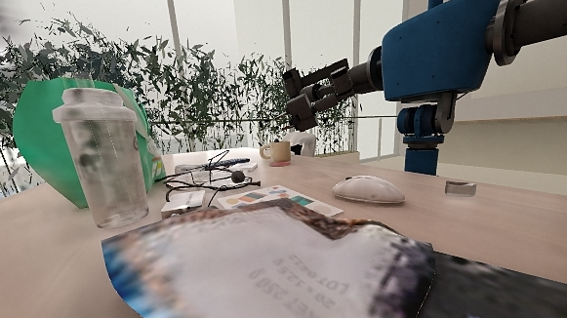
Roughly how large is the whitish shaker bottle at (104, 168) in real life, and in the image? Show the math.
Real size ≈ 16.2 cm
Opposite edges: (96, 120), (116, 227)
Apparent size = √((116 - 96)² + (227 - 120)²) = 109 px
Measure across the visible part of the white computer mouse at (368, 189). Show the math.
Real size ≈ 4.7 cm
Opposite edges: (368, 201), (370, 176)
Apparent size = √((370 - 368)² + (201 - 176)²) = 25 px
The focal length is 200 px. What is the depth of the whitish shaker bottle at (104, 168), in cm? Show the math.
Distance from the camera = focal length × real size / apparent size = 200 × 16.2 / 109 = 29.7 cm
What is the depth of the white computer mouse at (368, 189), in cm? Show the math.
Distance from the camera = focal length × real size / apparent size = 200 × 4.7 / 25 = 37.6 cm
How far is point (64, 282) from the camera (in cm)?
19.8
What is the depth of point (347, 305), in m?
0.14
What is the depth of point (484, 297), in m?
0.14
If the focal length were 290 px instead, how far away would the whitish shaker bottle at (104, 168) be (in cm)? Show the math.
Distance from the camera = focal length × real size / apparent size = 290 × 16.2 / 109 = 43.1 cm
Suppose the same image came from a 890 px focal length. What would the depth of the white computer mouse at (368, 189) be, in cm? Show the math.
Distance from the camera = focal length × real size / apparent size = 890 × 4.7 / 25 = 167.3 cm
